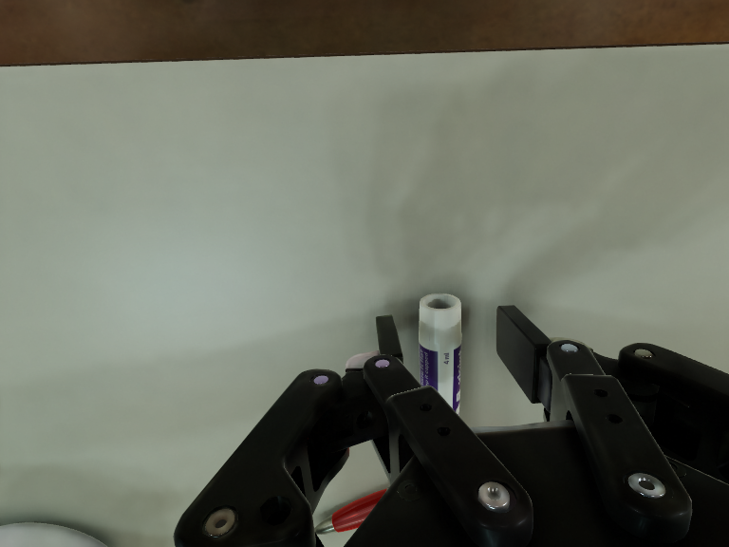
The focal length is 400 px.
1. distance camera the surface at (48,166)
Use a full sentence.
The range from the camera to the surface at (48,166) is 14 cm.
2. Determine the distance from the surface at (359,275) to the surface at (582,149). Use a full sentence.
The real-world distance between the surface at (359,275) and the surface at (582,149) is approximately 9 cm.
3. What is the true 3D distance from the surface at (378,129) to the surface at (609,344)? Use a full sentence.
The estimated distance from the surface at (609,344) to the surface at (378,129) is 15 cm.
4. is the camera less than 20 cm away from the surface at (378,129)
Yes
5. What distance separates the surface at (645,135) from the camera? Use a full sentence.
The estimated depth of the surface at (645,135) from the camera is 14 cm.
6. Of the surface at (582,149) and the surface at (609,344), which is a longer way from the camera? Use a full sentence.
For the surface at (582,149) versus the surface at (609,344), the deeper object is the surface at (609,344).
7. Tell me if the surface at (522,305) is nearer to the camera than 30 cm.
Yes
